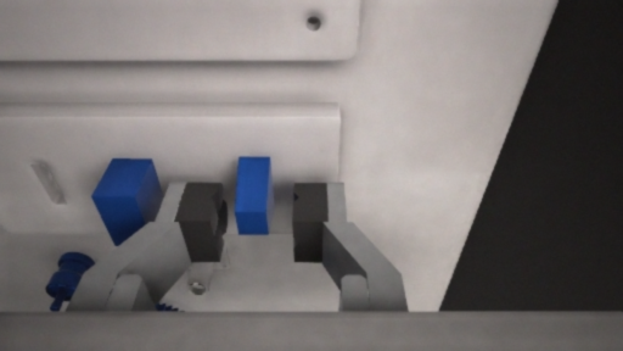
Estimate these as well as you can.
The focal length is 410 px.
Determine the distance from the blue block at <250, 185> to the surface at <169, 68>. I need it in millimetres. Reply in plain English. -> It comes to 38 mm.
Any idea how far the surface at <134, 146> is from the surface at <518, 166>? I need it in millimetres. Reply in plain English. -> I'd say 125 mm.
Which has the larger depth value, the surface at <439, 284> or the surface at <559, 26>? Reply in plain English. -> Looks like the surface at <439, 284>.
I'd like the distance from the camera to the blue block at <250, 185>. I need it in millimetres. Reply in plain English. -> The depth is 116 mm.
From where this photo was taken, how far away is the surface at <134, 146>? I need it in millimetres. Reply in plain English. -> Maybe 119 mm.
